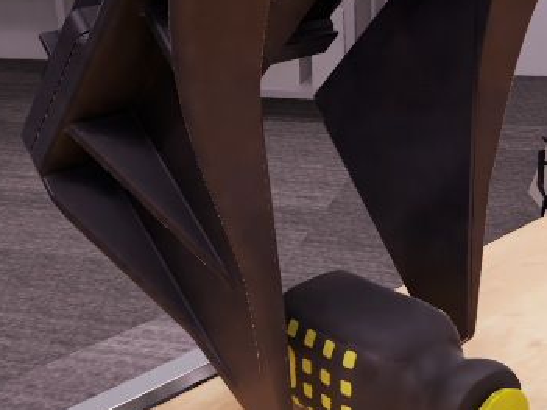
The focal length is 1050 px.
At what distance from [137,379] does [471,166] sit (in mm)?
326

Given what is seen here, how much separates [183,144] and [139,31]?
0.087 feet

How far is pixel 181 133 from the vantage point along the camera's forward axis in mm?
215

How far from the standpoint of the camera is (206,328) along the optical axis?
0.233 metres

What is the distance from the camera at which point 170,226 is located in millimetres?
219

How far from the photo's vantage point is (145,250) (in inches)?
9.36

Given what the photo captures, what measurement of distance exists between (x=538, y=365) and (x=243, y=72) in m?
0.123

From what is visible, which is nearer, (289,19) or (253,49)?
(253,49)

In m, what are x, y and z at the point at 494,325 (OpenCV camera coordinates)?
(0.061, 0.033, 0.288)

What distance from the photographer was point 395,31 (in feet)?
0.832

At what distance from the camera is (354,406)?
0.739 ft

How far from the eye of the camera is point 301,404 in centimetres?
24.5

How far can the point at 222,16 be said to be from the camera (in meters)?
0.182

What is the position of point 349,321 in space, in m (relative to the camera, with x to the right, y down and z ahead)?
(0.017, 0.026, 0.230)

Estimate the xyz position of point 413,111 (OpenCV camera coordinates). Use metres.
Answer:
(0.033, -0.022, 0.252)

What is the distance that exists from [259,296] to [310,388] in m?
0.037

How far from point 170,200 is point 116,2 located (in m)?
0.049

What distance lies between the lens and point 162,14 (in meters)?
0.193
